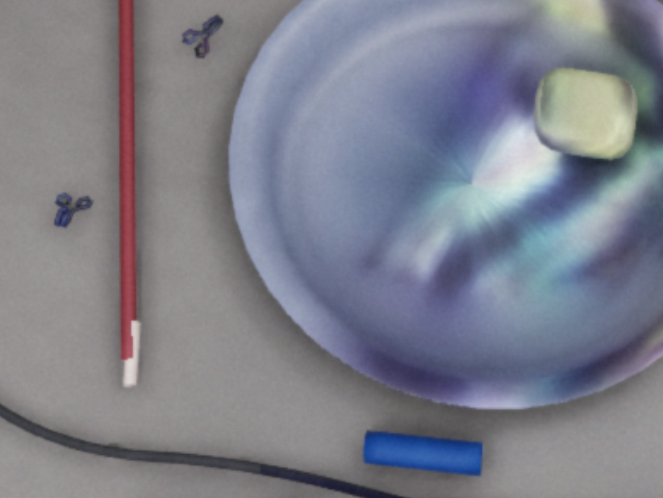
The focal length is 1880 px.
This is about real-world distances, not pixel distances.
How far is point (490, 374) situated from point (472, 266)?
0.04m

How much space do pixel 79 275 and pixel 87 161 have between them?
4.1cm

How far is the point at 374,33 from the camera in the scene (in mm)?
630

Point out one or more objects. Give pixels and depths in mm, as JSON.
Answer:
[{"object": "shallow round dish", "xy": [386, 185], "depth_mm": 615}]

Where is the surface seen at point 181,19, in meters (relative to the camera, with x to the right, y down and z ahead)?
(-0.052, -0.079, 0.647)

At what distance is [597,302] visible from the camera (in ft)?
1.95

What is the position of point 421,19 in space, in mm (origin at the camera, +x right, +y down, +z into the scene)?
(30, -77, 631)

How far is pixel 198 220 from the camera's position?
0.62 m

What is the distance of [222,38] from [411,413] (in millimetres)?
148

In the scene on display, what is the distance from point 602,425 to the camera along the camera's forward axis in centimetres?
58.3

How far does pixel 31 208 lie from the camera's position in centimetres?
62.9

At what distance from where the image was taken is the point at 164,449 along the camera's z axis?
0.60 m

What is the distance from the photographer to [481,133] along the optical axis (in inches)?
24.31

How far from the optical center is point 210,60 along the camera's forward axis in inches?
25.23
